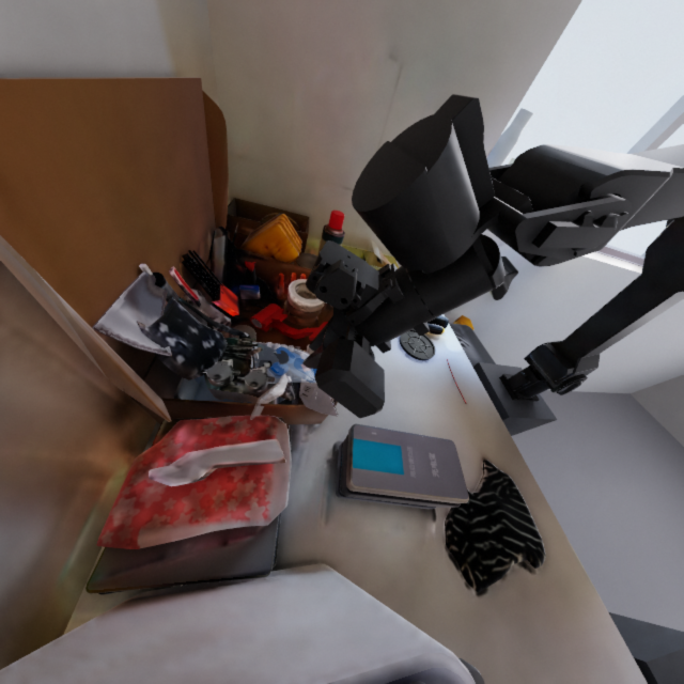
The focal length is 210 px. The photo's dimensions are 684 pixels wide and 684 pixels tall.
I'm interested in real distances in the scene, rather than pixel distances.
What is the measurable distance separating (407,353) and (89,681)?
48.3 centimetres

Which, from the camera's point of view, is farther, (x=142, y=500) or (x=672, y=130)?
(x=672, y=130)

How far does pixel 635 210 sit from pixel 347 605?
28.7 centimetres

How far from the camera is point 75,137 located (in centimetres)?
12.6

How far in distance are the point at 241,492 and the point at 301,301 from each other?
29.5cm

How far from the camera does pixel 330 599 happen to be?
131mm

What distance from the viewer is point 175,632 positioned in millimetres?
109

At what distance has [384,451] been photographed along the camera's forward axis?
24.8cm

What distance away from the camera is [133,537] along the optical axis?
0.554 feet

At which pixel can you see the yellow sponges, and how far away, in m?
(267, 242), 0.419 m

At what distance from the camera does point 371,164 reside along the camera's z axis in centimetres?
13.0

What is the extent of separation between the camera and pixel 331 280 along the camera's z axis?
155 mm

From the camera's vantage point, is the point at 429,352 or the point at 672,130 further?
the point at 672,130

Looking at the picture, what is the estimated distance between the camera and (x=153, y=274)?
0.701 ft

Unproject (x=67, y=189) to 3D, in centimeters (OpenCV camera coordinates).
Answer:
(-16.2, -9.0, 12.6)

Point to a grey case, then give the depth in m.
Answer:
(401, 459), 0.247 m

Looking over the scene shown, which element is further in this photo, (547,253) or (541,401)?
(541,401)

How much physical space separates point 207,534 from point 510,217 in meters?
0.344

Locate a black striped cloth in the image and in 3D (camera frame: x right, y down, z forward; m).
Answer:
(487,534), at (0.195, 0.257, 0.284)

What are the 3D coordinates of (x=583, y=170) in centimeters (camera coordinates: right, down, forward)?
(13.5, -9.6, 11.9)
